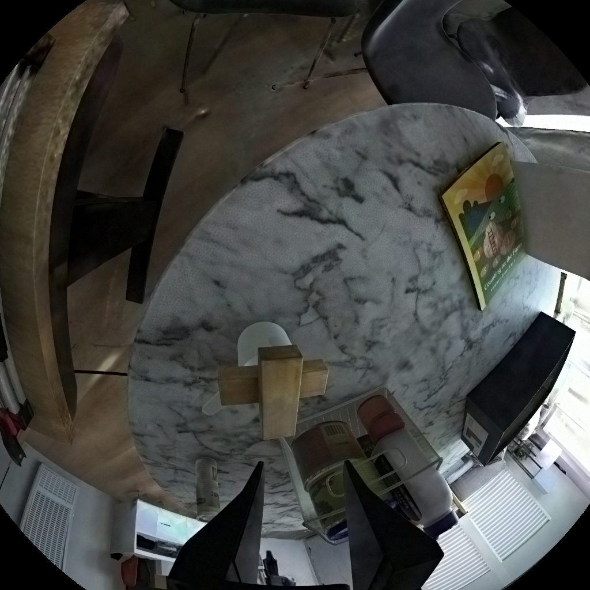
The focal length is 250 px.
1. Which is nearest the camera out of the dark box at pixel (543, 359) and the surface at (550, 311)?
dark box at pixel (543, 359)
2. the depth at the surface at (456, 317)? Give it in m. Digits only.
0.282
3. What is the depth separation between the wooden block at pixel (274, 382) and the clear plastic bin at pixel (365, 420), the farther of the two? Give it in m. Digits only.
0.104
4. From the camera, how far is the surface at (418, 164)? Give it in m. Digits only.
0.191
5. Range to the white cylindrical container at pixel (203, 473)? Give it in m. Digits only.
0.237
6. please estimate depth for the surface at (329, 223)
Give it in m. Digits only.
0.193
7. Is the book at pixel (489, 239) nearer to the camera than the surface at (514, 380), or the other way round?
book at pixel (489, 239)
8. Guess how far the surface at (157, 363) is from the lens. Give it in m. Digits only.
0.199
